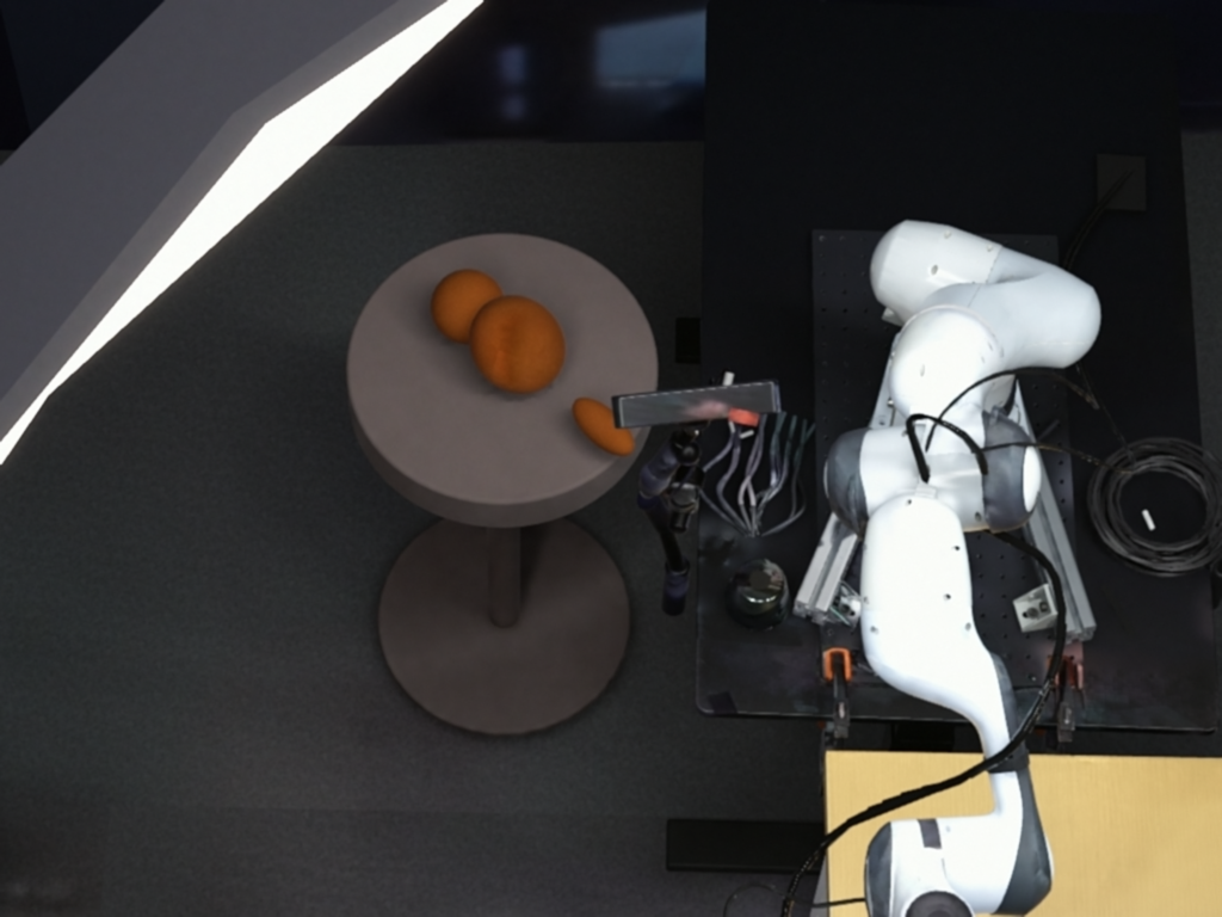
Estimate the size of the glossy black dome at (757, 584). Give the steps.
True size ~ 8.7 cm
Edge pixels: (757, 558), (757, 631)
Size in pixels = 631 - 558 = 73 px
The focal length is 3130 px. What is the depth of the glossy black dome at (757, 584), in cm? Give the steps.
Depth = focal length * true size / size in pixels = 3130 * 8.7 / 73 = 373.0 cm
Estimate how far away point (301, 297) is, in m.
4.701
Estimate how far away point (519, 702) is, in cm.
437.9
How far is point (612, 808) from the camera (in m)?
4.330
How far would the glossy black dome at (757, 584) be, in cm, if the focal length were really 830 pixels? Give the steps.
Depth = focal length * true size / size in pixels = 830 * 8.7 / 73 = 98.9 cm
